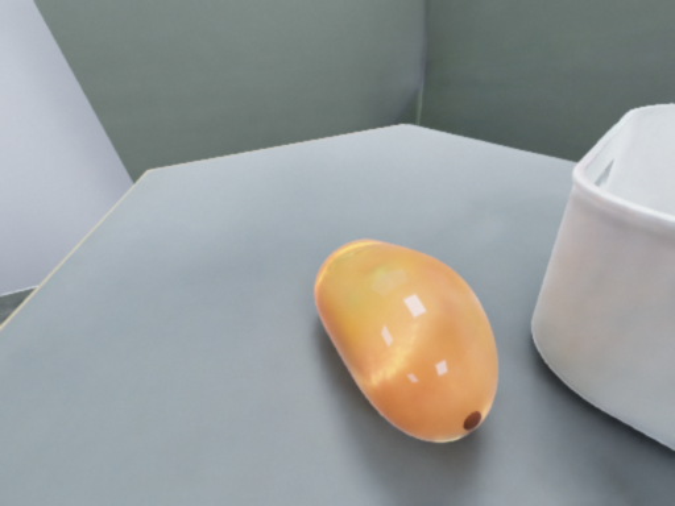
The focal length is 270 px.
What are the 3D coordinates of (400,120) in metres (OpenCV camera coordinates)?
(0.366, -0.773, 1.562)

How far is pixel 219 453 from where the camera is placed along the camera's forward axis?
4.45 inches

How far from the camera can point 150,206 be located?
365 mm

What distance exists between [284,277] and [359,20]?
1.528m

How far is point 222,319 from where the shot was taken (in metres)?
0.177

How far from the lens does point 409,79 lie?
1463 mm

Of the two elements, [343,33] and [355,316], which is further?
[343,33]

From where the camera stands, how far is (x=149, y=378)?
14.6 centimetres

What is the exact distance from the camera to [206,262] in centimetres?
23.5

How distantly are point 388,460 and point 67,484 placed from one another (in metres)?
0.131

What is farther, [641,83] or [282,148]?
[641,83]

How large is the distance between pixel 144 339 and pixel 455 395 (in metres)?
0.182

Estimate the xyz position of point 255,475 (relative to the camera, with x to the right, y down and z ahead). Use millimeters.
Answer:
(-33, 88, 106)

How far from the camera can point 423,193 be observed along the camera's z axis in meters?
0.312

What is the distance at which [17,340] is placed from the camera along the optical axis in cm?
18.0

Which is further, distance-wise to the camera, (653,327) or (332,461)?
(332,461)

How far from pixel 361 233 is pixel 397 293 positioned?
0.154 meters
